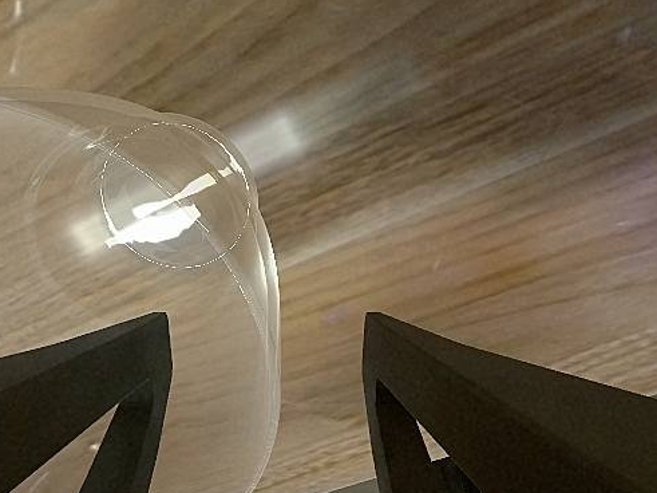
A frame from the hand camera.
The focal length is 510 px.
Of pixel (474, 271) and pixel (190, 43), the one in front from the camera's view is pixel (190, 43).
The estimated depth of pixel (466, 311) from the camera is 19.5 cm.
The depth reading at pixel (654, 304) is 19.4 cm.
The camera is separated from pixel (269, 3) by 15.5 cm.
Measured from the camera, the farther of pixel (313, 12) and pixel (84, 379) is pixel (313, 12).
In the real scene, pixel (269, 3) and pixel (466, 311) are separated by 12.7 cm, point to point.
